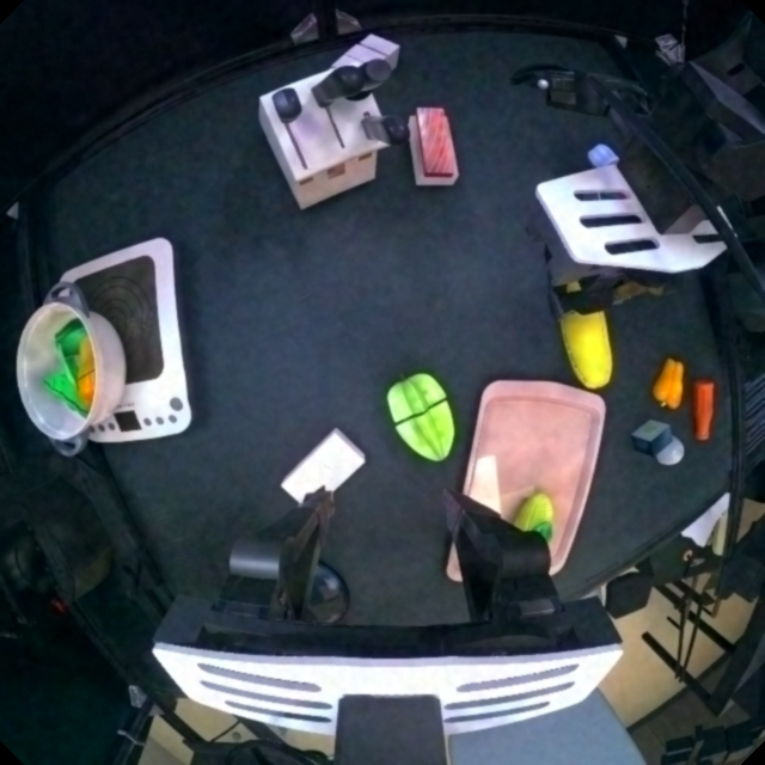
Which side of the fingers is the point at (44, 308) on, and how far over?
1. right by 29.6 centimeters 2. left by 29.6 centimeters
2
Looking at this frame, how far are the fingertips from the knife at pixel (334, 89)?
1. 22.3 centimeters 2. 40.2 centimeters
1
To aim at the toy salmon slice at pixel (438, 161), where should the TCP go, across and up or down?
1. right by 4.5 centimeters and up by 22.5 centimeters 2. left by 4.5 centimeters and down by 22.5 centimeters 3. right by 4.5 centimeters and down by 22.5 centimeters 4. left by 4.5 centimeters and up by 22.5 centimeters
1
